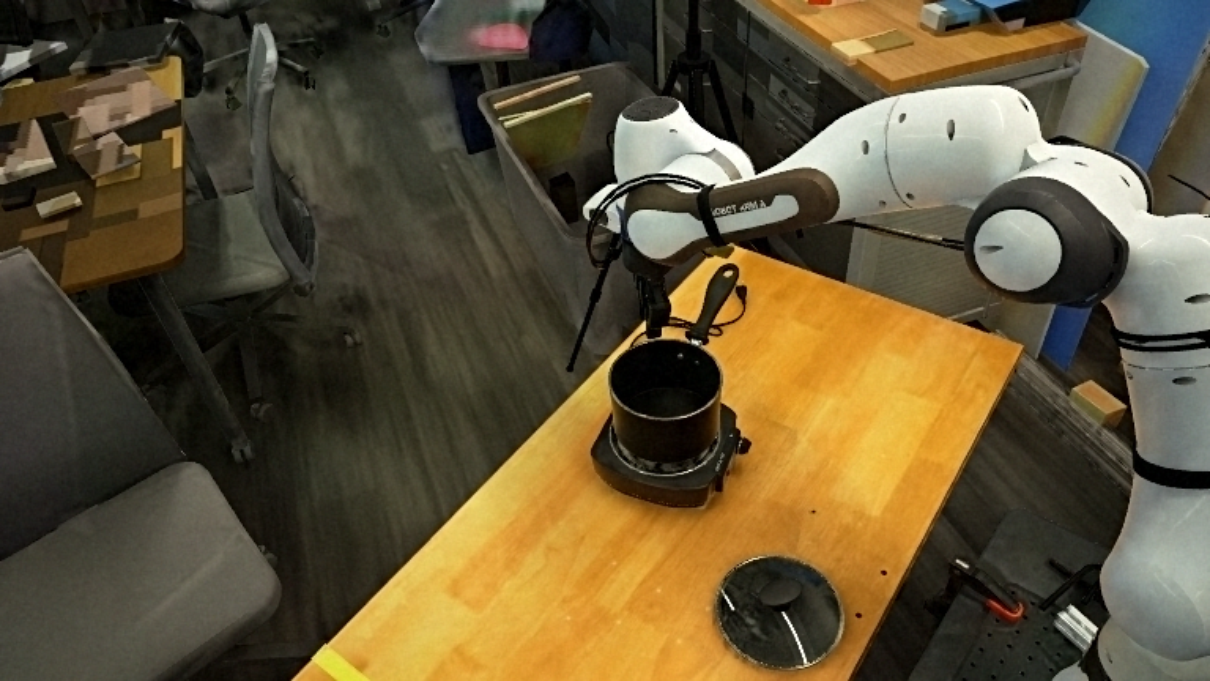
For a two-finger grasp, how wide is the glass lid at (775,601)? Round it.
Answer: 17 cm
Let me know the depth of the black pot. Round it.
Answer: 134 cm
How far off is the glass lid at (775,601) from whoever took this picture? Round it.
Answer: 110 cm
